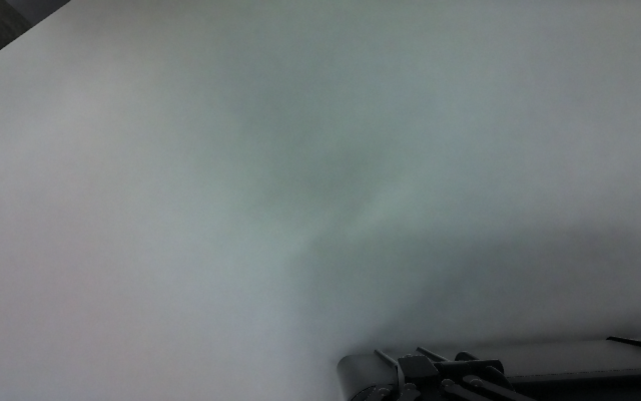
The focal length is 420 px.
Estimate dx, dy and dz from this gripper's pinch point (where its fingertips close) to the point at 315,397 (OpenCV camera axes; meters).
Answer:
(-0.042, 0.057, 0.099)

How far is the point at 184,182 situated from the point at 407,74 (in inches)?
7.01

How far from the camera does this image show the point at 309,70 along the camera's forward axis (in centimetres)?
30.5

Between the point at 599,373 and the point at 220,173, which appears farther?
the point at 220,173

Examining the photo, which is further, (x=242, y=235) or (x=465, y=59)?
(x=465, y=59)

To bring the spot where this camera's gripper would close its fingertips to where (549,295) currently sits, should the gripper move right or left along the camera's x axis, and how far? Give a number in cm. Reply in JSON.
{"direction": "right", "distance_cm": 12.8}

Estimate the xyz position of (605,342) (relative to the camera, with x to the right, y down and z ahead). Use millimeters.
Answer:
(197, 98, 292)

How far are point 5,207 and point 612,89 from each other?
44.5 centimetres

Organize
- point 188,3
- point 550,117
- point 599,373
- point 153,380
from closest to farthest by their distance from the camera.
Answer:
point 599,373 → point 153,380 → point 188,3 → point 550,117

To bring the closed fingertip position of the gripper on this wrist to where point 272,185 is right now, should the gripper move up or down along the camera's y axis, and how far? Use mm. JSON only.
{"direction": "up", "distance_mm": 86}

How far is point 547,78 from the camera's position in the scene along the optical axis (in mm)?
325

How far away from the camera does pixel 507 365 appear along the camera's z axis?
0.239m

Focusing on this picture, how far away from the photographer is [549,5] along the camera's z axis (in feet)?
1.085

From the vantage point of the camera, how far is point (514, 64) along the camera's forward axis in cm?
32.3

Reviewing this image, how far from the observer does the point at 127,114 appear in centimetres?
28.8

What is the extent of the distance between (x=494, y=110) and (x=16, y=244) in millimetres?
343

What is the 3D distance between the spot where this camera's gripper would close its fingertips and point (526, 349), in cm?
13.6

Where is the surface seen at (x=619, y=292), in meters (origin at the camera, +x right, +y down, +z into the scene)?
(0.223, 0.068, 0.315)

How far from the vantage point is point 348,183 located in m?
0.300

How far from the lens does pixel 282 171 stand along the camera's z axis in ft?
0.970

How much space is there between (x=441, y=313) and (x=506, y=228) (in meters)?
0.079

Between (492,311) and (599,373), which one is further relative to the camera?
(492,311)

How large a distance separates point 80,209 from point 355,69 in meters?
0.212

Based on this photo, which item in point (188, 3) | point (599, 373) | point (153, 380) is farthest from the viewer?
point (188, 3)

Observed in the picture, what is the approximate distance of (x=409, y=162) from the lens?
306 mm

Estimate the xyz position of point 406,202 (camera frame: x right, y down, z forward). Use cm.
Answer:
(6.2, 0.1, 30.3)

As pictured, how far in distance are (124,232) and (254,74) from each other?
0.140 metres
